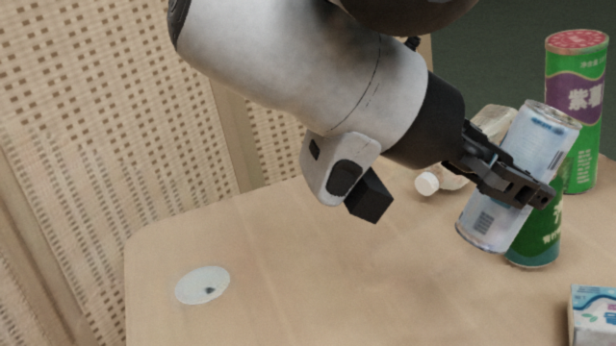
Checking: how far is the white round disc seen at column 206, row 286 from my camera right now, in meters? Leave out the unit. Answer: 0.725
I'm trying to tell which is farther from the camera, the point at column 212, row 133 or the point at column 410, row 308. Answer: point at column 212, row 133
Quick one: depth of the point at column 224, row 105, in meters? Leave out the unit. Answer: 1.178
